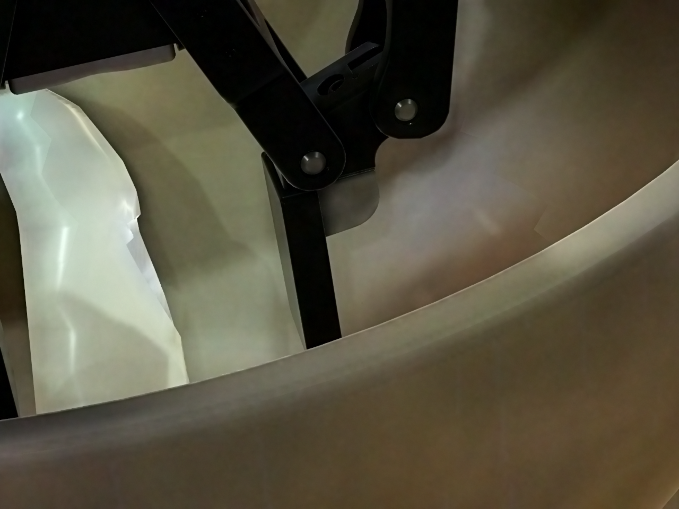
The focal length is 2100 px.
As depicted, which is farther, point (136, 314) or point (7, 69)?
point (136, 314)

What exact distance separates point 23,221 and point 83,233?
1.4 cm

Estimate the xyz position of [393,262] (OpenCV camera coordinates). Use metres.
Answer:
(0.012, 0.002, 0.476)

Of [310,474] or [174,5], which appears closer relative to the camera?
[310,474]

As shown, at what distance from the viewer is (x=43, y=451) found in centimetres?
25.7

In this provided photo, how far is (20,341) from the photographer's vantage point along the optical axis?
0.48 m

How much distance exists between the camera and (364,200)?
39.2cm

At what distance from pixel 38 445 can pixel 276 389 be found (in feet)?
0.10

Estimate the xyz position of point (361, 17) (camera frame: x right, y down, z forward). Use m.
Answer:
(0.004, -0.044, 0.392)

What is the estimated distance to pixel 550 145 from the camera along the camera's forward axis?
1.504 ft

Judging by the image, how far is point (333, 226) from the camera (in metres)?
0.39

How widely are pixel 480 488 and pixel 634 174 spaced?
0.16 metres

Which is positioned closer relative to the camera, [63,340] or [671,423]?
[671,423]

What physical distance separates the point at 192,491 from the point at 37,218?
0.21m

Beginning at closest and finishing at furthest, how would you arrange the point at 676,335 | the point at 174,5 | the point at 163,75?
the point at 676,335 → the point at 174,5 → the point at 163,75

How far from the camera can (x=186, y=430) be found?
0.847 feet

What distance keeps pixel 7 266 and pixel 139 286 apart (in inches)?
1.98

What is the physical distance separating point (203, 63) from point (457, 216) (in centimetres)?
12.4

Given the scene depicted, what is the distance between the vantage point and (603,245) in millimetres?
279

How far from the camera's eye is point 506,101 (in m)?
0.47

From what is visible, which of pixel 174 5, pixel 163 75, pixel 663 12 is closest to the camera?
pixel 174 5

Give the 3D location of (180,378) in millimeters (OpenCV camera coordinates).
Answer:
(-34, 26, 444)

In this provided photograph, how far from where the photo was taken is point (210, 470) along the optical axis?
26.2cm
